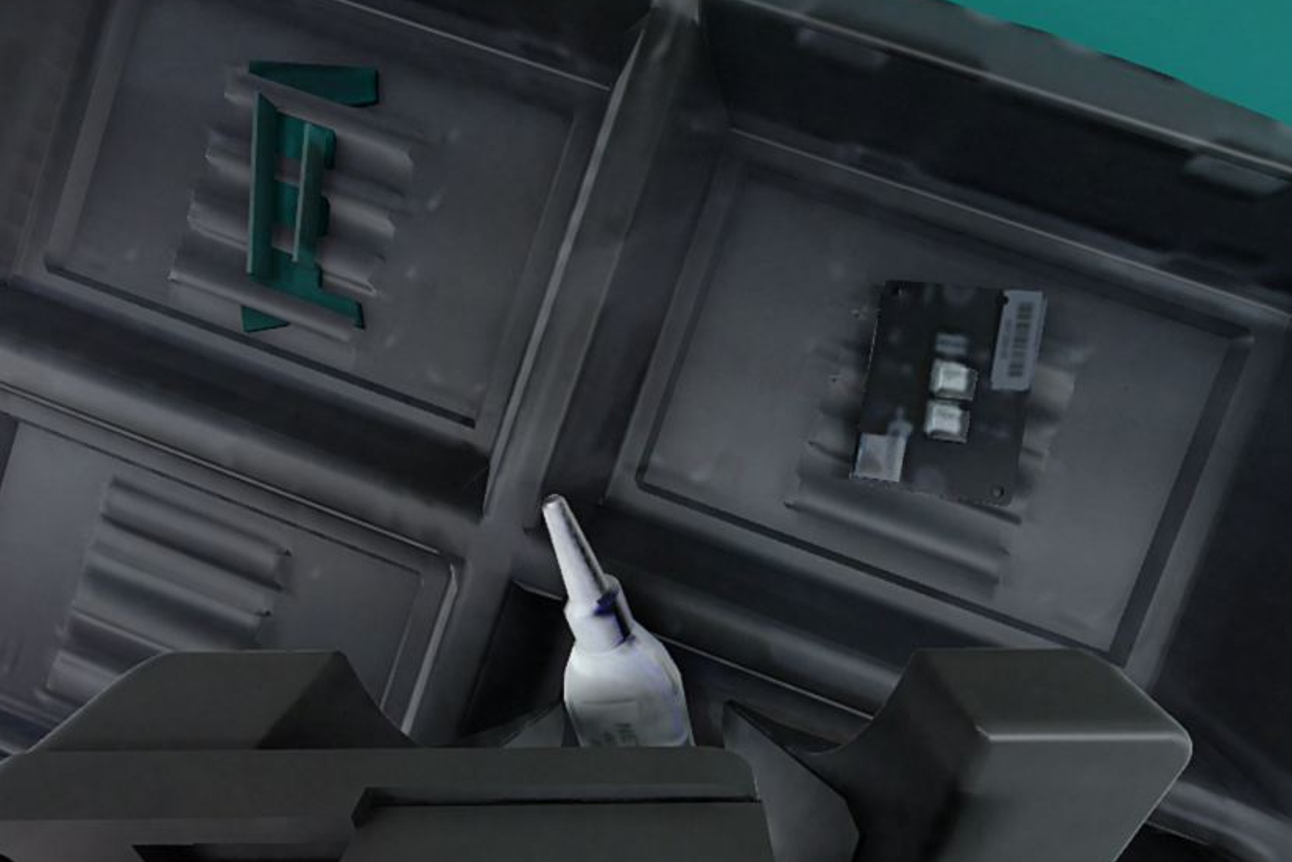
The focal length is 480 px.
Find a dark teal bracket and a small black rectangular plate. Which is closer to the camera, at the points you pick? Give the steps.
Dark teal bracket: at (279, 272), depth ≈ 17.4 cm
Small black rectangular plate: at (943, 385), depth ≈ 14.9 cm
Depths: 14.9 < 17.4
Closer to the camera: small black rectangular plate
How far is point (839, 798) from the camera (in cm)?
6.7
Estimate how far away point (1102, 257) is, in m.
0.156
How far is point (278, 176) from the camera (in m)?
0.173
